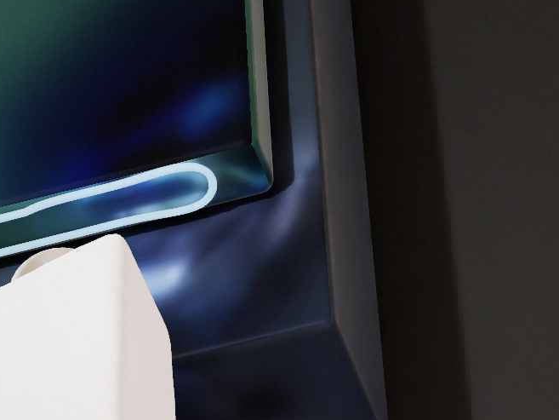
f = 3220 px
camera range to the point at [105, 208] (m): 1.33
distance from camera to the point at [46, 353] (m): 0.85
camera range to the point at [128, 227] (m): 1.34
